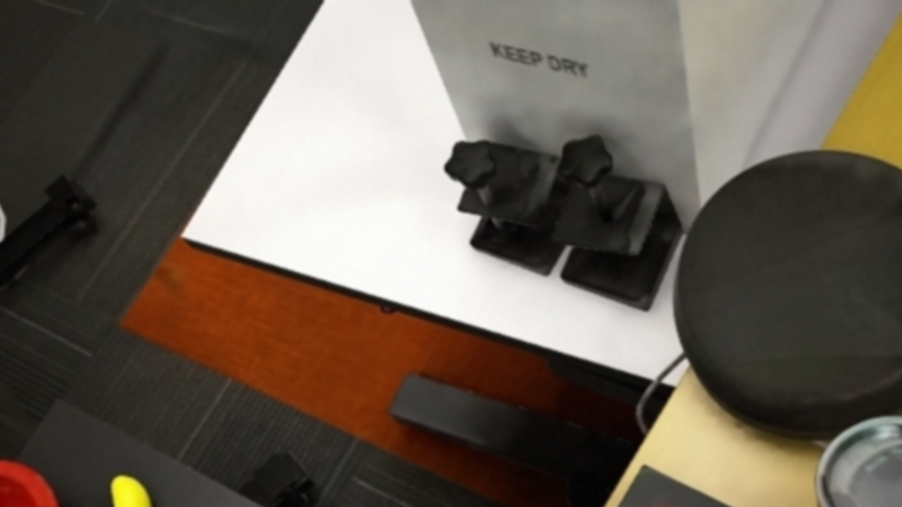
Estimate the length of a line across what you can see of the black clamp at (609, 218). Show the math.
True size: about 11.3 cm
Edge pixels: (564, 202), (679, 244)
Size in pixels = sqrt((679 - 564)^2 + (244 - 202)^2) = 122 px
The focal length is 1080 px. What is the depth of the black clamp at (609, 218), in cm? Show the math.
Distance = focal length * true size / size in pixels = 1080 * 11.3 / 122 = 100.0 cm
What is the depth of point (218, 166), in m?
2.114
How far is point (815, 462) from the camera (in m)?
0.751
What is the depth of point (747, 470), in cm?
76.3
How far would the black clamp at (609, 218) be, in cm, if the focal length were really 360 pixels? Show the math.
Distance = focal length * true size / size in pixels = 360 * 11.3 / 122 = 33.3 cm
